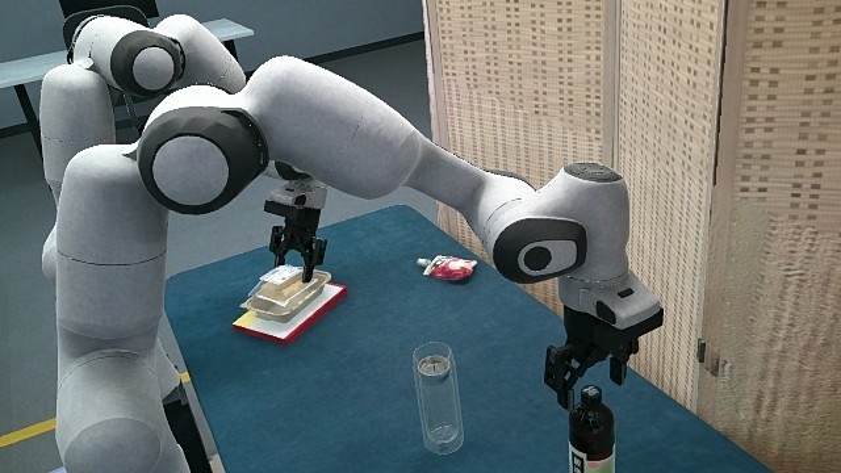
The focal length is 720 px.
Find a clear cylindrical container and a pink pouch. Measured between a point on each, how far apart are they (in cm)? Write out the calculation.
Clear cylindrical container: at (444, 407), depth ≈ 113.1 cm
Pink pouch: at (460, 268), depth ≈ 163.7 cm
Offset across the image ≈ 20.4 cm
Depth offset = 163.7 - 113.1 = 50.6 cm
Straight-line distance = √(offset across the image² + depth offset²) = √(20.4² + 50.6²) = 54.6 cm
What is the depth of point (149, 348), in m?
0.856
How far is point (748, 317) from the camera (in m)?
1.110
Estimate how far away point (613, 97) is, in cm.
147.8
